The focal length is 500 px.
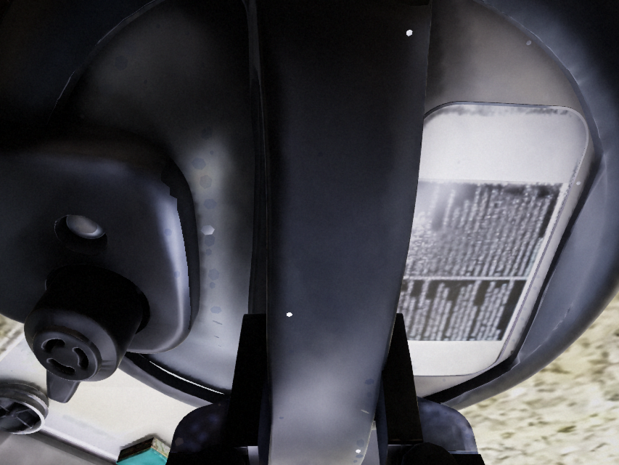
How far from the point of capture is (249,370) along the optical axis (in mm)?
116

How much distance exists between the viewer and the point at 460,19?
124 millimetres

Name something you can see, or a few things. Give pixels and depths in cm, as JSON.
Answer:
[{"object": "sink strainer", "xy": [22, 403], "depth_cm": 60.8}]

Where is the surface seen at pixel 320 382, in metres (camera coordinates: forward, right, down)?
(0.116, 0.003, 0.035)

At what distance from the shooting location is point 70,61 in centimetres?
13.0

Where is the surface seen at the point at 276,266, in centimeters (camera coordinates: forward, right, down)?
(10.4, -0.7, 0.7)

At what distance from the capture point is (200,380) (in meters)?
0.21

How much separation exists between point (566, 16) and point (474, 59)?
0.074ft

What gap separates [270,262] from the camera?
0.342 feet

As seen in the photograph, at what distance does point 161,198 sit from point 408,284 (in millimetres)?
83

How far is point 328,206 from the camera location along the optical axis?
10.0 centimetres

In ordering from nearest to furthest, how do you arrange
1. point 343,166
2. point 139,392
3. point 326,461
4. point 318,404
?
point 343,166
point 318,404
point 326,461
point 139,392

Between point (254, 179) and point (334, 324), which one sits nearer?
point (334, 324)

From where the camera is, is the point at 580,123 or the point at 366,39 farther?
the point at 580,123

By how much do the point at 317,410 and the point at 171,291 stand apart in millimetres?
62

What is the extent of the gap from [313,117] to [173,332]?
100 mm

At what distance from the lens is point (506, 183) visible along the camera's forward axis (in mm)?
143

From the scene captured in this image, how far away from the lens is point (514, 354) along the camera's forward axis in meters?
0.19
